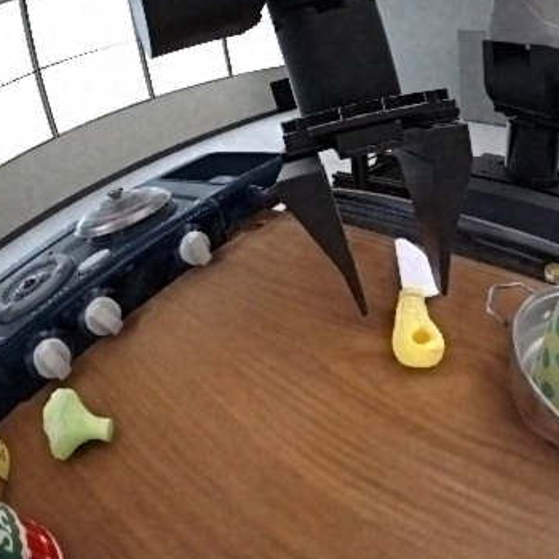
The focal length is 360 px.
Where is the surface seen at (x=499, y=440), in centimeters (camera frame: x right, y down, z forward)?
(9.5, 7.0, 12.3)

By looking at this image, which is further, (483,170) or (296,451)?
(483,170)

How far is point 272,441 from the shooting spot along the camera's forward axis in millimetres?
151

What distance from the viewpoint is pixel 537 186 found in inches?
10.70

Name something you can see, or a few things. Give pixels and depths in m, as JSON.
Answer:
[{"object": "green broccoli", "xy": [64, 417], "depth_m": 0.150}, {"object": "yellow handled toy knife", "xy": [424, 336], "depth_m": 0.165}, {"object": "silver pot lid", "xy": [106, 221], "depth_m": 0.261}, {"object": "stove knob", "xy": [103, 321], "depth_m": 0.223}]

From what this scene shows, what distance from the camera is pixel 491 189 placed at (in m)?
0.289

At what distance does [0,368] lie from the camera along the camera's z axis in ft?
0.587

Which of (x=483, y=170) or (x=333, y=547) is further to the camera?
(x=483, y=170)

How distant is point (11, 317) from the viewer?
210mm

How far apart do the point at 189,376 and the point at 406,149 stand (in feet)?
0.581

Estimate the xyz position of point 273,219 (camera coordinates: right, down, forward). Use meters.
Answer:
(-0.006, -0.058, 0.339)

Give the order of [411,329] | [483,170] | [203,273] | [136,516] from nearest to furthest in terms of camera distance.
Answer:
[136,516] < [411,329] < [203,273] < [483,170]

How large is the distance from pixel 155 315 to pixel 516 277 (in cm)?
25.8

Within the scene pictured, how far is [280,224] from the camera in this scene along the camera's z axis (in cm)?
32.8

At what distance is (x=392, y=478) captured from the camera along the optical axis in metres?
0.124

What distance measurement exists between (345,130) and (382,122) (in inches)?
0.65

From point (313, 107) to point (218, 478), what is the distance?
17.9 centimetres

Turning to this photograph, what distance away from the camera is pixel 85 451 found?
6.29 inches
